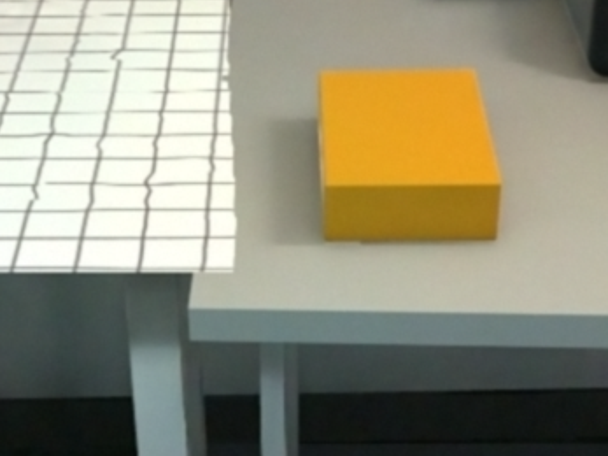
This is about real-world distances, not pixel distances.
distance from the spot at pixel 223,369 to the spot at pixel 191,160: 79.5 cm.
foreground pick, the orange box at 405,188 vs the spot at pixel 223,369: The orange box at 405,188.
nearest pick (the spot at pixel 111,79, the spot at pixel 505,269): The spot at pixel 505,269.
the spot at pixel 191,160 depth (from camera): 120.2 cm.
the spot at pixel 95,432 z-depth: 199.8 cm.
depth reading for the spot at pixel 48,186: 116.8 cm.
Euclidean the spot at pixel 111,79–the orange box at 405,188: 36.7 cm.
measured distance the spot at pixel 505,269 to the spot at pixel 475,251: 3.0 cm.
